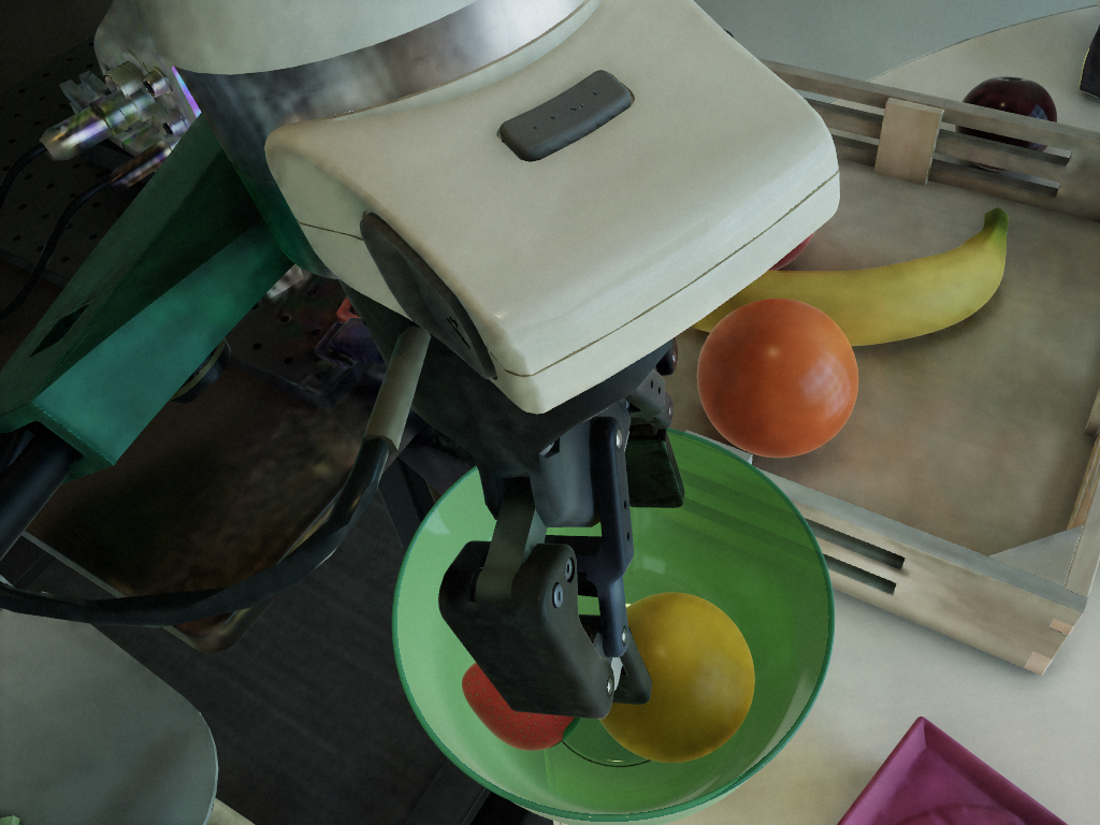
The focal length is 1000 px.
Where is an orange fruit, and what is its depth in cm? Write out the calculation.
Pixel: (761, 402)
Edges: (697, 378), (858, 378)
Apparent span = 858 - 697 = 161 px
Real span ≈ 7.0 cm
Depth = focal length * real span / apparent span = 1000 * 7.0 / 161 = 43.5 cm
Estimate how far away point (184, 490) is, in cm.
54.9
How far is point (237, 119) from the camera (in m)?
0.172
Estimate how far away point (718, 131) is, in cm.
15.1
